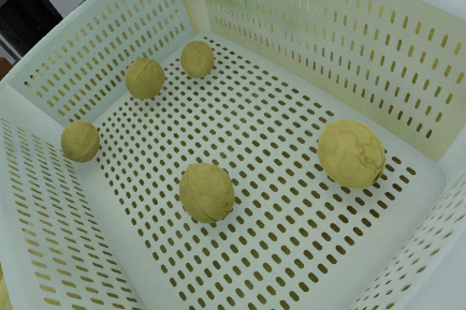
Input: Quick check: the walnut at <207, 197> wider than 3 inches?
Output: no
